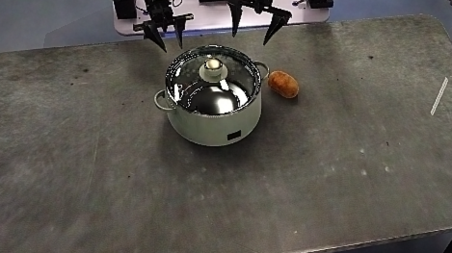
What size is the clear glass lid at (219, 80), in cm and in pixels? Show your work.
Actual size ≈ 23.7 cm
Edges: (165, 80), (261, 80)
Size in the image = 261 - 165 = 96 px
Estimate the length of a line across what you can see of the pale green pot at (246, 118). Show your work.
Actual size ≈ 23.4 cm
Edges: (167, 116), (259, 116)
Size in the image = 259 - 167 = 92 px
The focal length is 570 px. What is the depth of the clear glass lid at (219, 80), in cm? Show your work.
Depth = focal length * actual size / size in the image = 570 * 23.7 / 96 = 140.7 cm
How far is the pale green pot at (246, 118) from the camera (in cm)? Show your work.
Depth = focal length * actual size / size in the image = 570 * 23.4 / 92 = 145.0 cm
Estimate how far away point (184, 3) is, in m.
1.783
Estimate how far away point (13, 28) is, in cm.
272.3
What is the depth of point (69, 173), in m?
1.395
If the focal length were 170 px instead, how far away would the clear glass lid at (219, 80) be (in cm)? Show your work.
Depth = focal length * actual size / size in the image = 170 * 23.7 / 96 = 42.0 cm
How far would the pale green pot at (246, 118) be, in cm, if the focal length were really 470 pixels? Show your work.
Depth = focal length * actual size / size in the image = 470 * 23.4 / 92 = 119.5 cm
